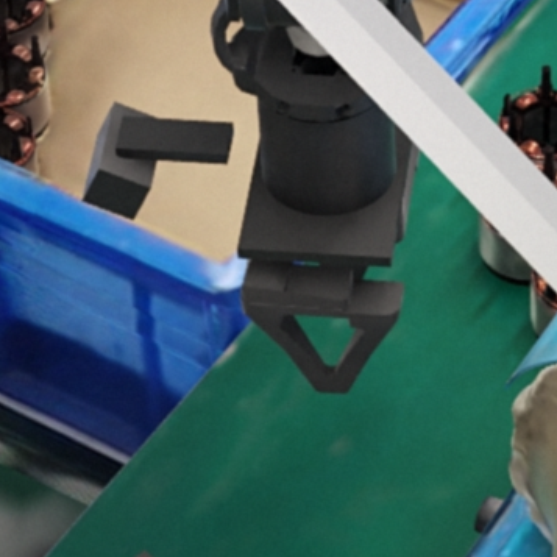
Along the viewing direction, how far away is the spot at pixel column 33, row 188? Measure in m. Return JSON.
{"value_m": 2.30}
Along the viewing direction, how far away is the spot at pixel column 103, row 534? Measure in m. Return JSON.
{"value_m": 2.15}
Along the viewing direction, how far away is the spot at pixel column 425, row 186? Measure in m. Return JSON.
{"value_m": 2.30}
Along the viewing direction, how far away is the spot at pixel column 83, row 178? Measure in m. Return JSON.
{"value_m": 2.46}
Along the viewing direction, how far away is the spot at pixel column 509, row 322? Measure in m. Return JSON.
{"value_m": 2.24}
Along the viewing direction, how far away is the spot at pixel column 197, row 133? Measure in m. Return JSON.
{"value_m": 2.01}
Check whether the distance from the camera to the spot at pixel column 383, row 69 is below 0.5 m. Return JSON.
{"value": false}
What distance separates the spot at pixel column 425, row 186 from the spot at pixel column 103, row 534? Measure in m. Return JSON.
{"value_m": 0.27}
